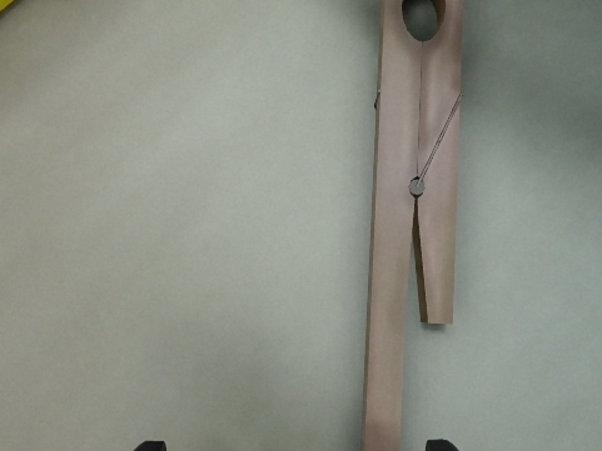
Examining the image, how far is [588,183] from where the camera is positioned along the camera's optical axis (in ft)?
0.60

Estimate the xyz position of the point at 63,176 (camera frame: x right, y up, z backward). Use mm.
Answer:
(-56, 11, -187)

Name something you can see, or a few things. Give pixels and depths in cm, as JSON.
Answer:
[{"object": "wooden test tube holder", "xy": [409, 110], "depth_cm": 17.5}]

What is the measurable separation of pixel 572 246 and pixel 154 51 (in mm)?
108

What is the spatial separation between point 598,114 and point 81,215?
123 millimetres

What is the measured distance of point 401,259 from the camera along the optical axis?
17.1 centimetres

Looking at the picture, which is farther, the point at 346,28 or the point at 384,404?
the point at 346,28

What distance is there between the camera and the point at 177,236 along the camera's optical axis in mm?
185

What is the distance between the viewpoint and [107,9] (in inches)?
7.54

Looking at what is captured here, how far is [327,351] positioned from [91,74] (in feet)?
0.28

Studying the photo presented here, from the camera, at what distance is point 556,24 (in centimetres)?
18.8

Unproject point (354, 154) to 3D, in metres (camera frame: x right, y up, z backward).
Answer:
(0.013, 0.017, -0.186)

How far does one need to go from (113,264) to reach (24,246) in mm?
21

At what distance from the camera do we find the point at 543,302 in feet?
0.60

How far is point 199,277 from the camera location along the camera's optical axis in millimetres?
184

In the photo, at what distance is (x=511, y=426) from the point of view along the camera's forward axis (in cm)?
17.9
